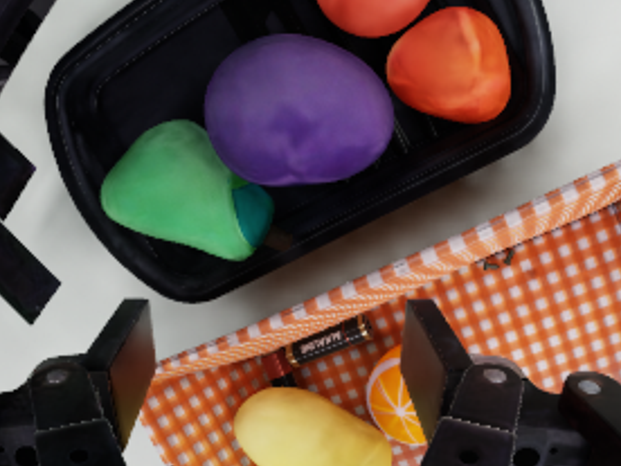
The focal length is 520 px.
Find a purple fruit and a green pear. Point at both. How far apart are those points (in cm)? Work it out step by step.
Purple fruit: at (322, 88), depth ≈ 19.4 cm
Green pear: at (172, 156), depth ≈ 22.5 cm
Difference in the image plane ≈ 6.7 cm
Depth difference = 22.5 - 19.4 = 3.1 cm
Total distance = √(difference in the image plane² + depth difference²) = √(6.7² + 3.1²) = 7.4 cm
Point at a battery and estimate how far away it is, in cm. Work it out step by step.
Location: (327, 336)
Edge pixels: (287, 357), (371, 324)
Size in pixels = √((371 - 287)² + (357 - 324)²) = 90 px
True size ≈ 5.0 cm
Distance from the camera = focal length · true size / size in pixels = 520 · 5.0 / 90 = 28.9 cm
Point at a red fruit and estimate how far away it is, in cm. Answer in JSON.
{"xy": [448, 59], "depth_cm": 19.0}
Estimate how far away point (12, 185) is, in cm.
30.6
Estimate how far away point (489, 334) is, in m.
0.256
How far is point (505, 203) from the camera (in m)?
0.261
